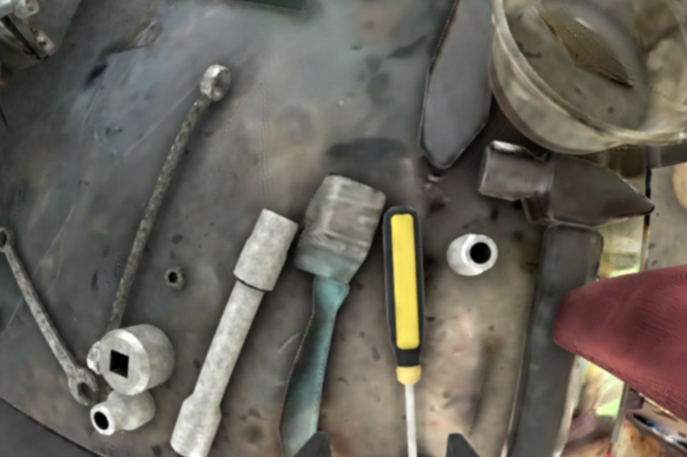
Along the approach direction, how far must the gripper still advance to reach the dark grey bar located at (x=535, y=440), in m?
0.077 metres

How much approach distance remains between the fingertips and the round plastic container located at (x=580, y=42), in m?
0.140 metres

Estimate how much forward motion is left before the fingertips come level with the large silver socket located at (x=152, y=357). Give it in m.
0.084 metres

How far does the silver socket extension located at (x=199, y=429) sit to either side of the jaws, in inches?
4.0 inches left

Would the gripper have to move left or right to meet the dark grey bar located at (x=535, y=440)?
right

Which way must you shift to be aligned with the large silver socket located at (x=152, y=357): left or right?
left

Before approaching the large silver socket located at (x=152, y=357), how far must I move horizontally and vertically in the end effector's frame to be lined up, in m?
0.127 metres left, then 0.044 metres down

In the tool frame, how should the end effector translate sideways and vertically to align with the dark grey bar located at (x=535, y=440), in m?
0.075 metres right, then 0.088 metres down

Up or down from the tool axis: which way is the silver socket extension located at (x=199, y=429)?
down

